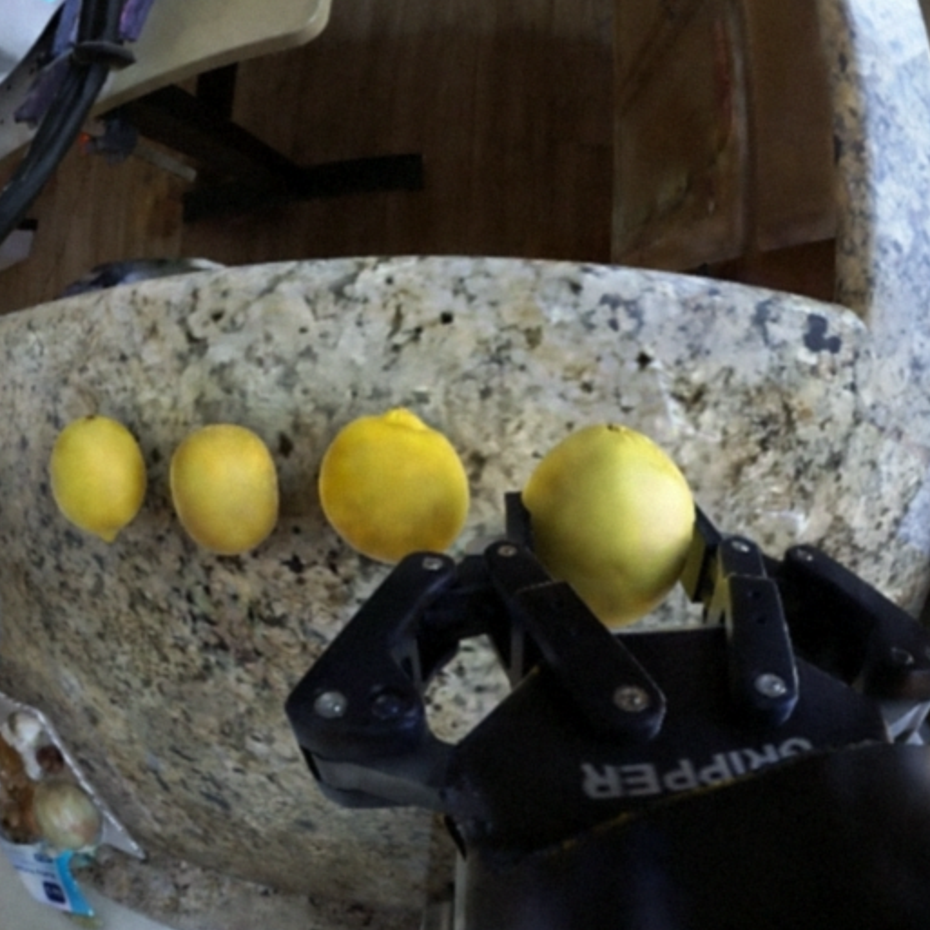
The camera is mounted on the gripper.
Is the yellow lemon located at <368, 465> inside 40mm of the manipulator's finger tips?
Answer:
no
